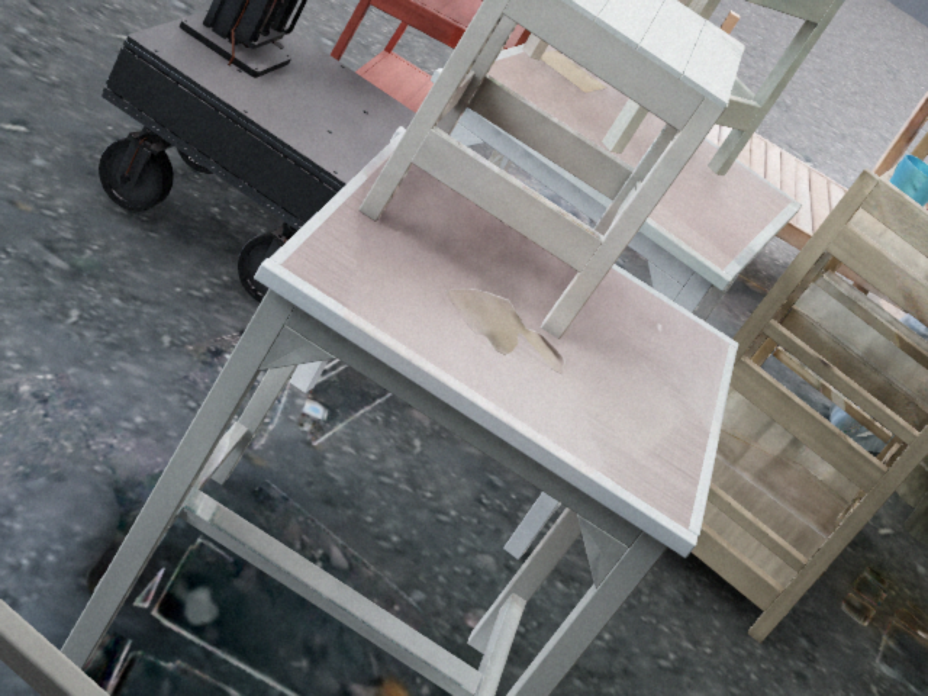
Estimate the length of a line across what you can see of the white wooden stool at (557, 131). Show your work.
Physical size: about 31.0 cm
Opposite edges: (447, 60), (662, 198)
Size in the image = sqrt((662 - 447)^2 + (198 - 60)^2) = 255 px
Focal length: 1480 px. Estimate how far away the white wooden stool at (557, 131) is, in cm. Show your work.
Distance = focal length * physical size / size in the image = 1480 * 31.0 / 255 = 179.9 cm
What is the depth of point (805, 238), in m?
4.174
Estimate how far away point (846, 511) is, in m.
3.196
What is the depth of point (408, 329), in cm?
173.0
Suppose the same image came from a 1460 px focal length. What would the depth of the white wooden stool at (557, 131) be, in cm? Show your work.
Distance = focal length * physical size / size in the image = 1460 * 31.0 / 255 = 177.5 cm
